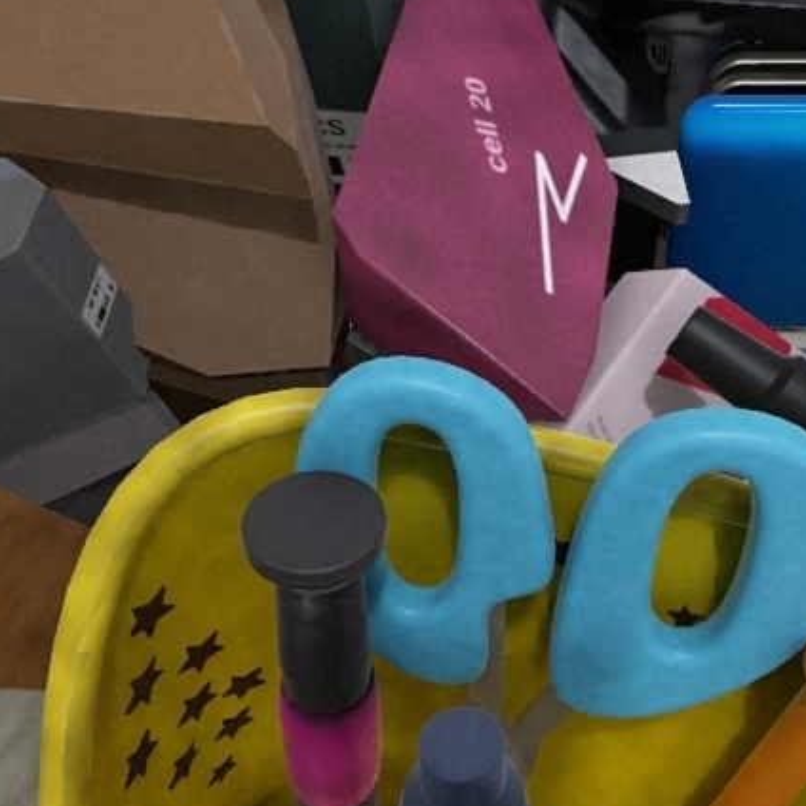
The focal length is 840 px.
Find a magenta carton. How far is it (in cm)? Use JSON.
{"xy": [510, 187], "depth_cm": 21.0}
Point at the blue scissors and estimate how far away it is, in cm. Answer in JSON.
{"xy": [508, 535], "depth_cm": 11.1}
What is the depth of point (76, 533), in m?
0.162
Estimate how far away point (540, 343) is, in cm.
19.0
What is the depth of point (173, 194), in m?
0.195
